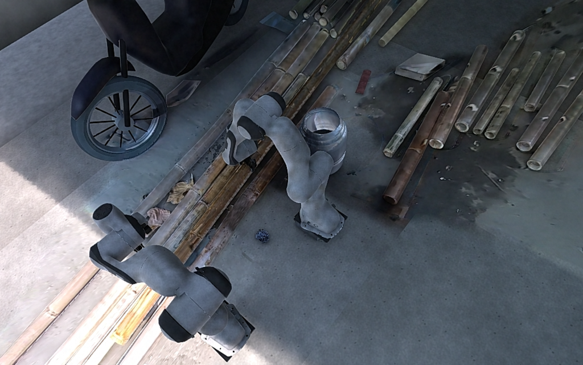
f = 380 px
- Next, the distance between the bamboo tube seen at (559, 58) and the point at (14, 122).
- Roughly 3.51 m.
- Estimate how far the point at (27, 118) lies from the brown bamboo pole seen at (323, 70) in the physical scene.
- It comes to 2.02 m.
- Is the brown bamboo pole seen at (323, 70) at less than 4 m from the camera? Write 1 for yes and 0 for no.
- 1
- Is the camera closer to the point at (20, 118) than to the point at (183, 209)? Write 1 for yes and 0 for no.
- 0
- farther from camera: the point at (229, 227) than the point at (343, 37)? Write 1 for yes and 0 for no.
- 0
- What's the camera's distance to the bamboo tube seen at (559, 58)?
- It's roughly 2.29 m from the lens.
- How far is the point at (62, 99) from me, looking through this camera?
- Roughly 2.66 m from the viewpoint.
